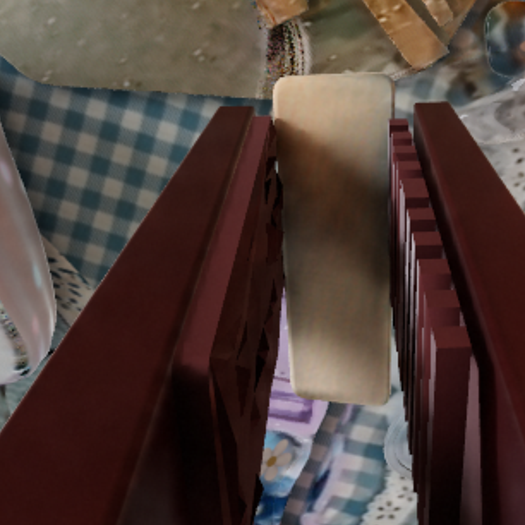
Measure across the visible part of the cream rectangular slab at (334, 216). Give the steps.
Real size ≈ 3.8 cm
Edges: (334, 74), (334, 401)
Size in pixels = 401 - 74 = 327 px
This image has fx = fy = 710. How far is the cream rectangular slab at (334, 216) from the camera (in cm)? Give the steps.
Depth = focal length · real size / size in pixels = 710 · 3.8 / 327 = 8.3 cm
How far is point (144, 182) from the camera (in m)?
0.310
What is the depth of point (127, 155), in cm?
30.8
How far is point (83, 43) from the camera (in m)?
0.291
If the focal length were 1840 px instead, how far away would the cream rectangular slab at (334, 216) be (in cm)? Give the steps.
Depth = focal length · real size / size in pixels = 1840 · 3.8 / 327 = 21.4 cm
